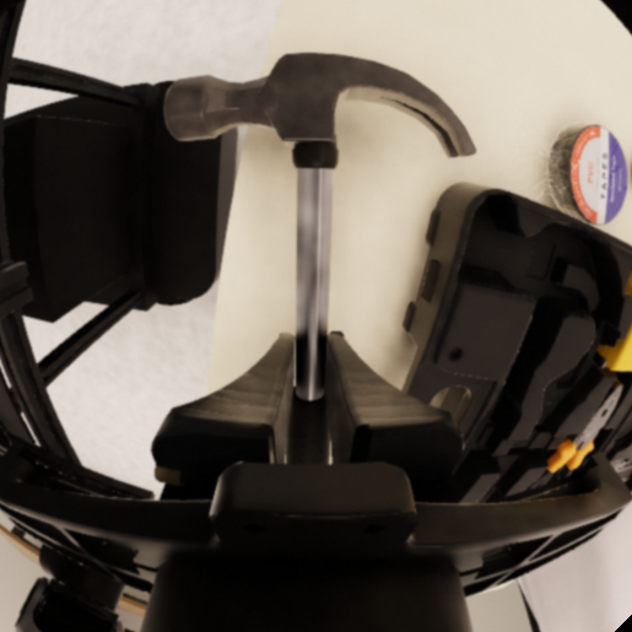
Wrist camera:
How far does the camera sit from the point at 81,77, in cm? Just the number. -> 30.5
please estimate depth for the point at 433,545
(Unit: cm) Just the number. -> 3.1
Where along the depth axis is the point at 181,367, counting from the camera, in cm? Just the number. -> 108.9
Tell me whether the point at 3,450 is closer to the camera than the point at 382,223. True or false? -> False.
how far away is the point at 44,239 from the camera in this shot
(Unit: cm) Just the number. -> 36.6
What's the distance from my viewpoint to the point at 268,6, in cm? Just the number. -> 57.3
